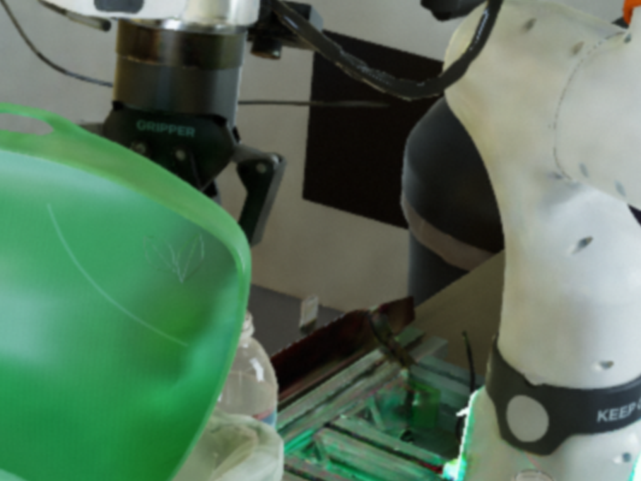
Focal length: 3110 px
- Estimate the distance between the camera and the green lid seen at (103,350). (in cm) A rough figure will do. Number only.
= 163
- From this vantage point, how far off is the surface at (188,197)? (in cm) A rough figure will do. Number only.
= 163
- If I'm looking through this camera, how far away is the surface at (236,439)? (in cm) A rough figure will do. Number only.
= 184
